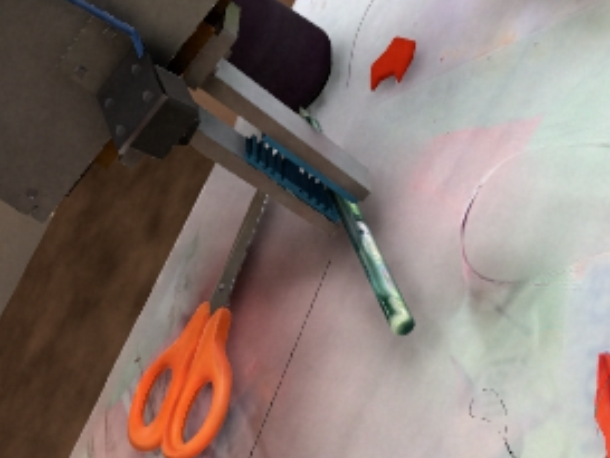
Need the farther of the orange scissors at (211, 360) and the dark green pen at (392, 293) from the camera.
orange scissors
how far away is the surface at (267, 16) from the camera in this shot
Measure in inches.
21.0
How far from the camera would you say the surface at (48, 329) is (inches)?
93.6
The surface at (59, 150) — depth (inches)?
17.7
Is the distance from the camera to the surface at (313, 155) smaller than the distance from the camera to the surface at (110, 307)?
yes
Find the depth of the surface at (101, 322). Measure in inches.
88.3
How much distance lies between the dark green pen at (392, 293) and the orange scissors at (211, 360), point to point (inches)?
4.6
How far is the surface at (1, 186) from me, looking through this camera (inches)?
18.0
